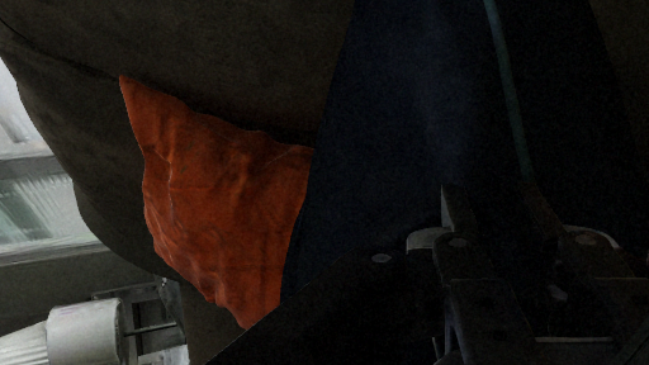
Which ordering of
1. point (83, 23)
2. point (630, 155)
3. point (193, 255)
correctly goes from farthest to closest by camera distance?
point (193, 255) > point (83, 23) > point (630, 155)

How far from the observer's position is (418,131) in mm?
173

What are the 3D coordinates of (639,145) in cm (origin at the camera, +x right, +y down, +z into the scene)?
(16.4, -2.0, 27.4)

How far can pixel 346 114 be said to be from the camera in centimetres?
20.0

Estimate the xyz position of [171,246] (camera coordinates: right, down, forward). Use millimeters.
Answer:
(-193, 82, 713)

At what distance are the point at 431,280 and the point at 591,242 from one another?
38 mm

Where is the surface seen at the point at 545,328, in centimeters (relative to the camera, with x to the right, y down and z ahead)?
(6.3, 4.2, 15.1)

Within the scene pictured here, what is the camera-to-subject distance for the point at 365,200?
0.188 m

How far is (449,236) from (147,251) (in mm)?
1024

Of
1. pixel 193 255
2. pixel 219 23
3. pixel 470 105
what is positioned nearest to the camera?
pixel 470 105

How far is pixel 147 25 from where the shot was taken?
1.814 ft

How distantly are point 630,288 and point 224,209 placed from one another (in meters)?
0.526

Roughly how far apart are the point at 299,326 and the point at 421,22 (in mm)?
108

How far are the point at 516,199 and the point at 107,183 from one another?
2.739 feet

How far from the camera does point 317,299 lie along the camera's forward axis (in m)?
0.108

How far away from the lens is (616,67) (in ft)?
0.937

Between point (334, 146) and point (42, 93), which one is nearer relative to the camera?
point (334, 146)

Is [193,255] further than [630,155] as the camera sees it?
Yes

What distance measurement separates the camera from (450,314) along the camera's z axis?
101mm

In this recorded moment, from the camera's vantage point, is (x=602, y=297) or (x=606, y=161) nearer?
(x=602, y=297)

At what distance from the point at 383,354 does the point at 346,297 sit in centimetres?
2.6

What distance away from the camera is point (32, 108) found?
2.756ft

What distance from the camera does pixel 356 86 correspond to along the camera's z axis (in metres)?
0.195
